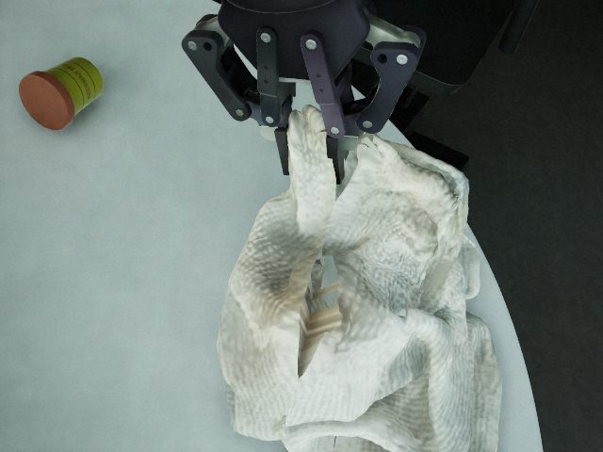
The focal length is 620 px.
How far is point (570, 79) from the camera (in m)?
2.105
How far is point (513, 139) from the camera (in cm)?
184.4
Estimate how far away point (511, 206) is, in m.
1.654
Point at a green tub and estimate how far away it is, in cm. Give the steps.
Location: (80, 83)
Opposite edges: (64, 62), (92, 100)
Size in the image = √((92 − 64)² + (100 − 62)²) = 47 px
Real size ≈ 3.8 cm
Depth = focal length × real size / size in the image = 620 × 3.8 / 47 = 50.1 cm
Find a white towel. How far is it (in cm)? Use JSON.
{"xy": [416, 322], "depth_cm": 35.3}
